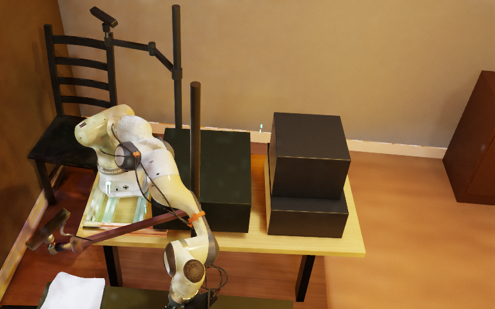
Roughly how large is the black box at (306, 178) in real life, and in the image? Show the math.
Real size: about 52.7 cm
Opposite edges: (304, 236), (310, 113)
Apparent size = sqrt((310 - 304)^2 + (236 - 113)^2) = 123 px
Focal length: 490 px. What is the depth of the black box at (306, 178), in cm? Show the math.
Distance = focal length * real size / apparent size = 490 * 52.7 / 123 = 209.9 cm
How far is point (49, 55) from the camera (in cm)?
288.5
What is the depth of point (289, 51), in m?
3.237
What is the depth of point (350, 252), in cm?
206.2
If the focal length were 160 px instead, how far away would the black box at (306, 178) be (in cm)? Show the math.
Distance = focal length * real size / apparent size = 160 * 52.7 / 123 = 68.6 cm
